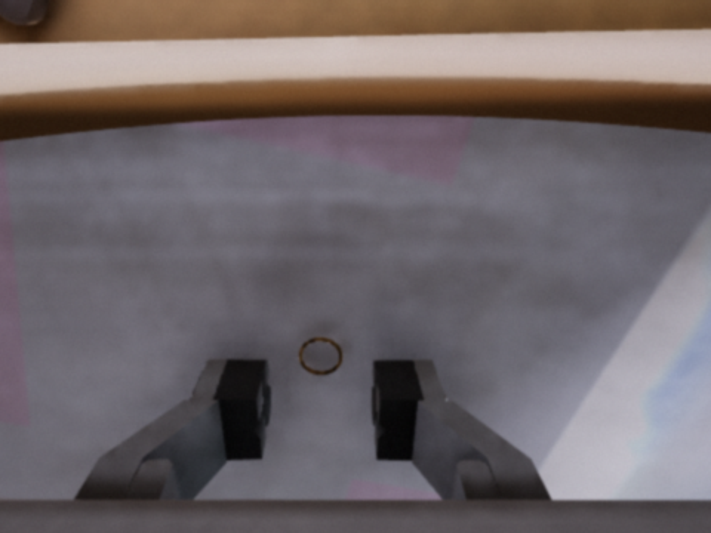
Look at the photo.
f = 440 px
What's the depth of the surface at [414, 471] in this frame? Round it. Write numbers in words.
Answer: fifteen centimetres
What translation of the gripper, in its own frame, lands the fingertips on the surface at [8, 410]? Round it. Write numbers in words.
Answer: left by ten centimetres, down by two centimetres, forward by one centimetre
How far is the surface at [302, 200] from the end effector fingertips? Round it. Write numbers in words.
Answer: five centimetres
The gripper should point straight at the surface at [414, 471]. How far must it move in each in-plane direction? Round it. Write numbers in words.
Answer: right by three centimetres, down by five centimetres
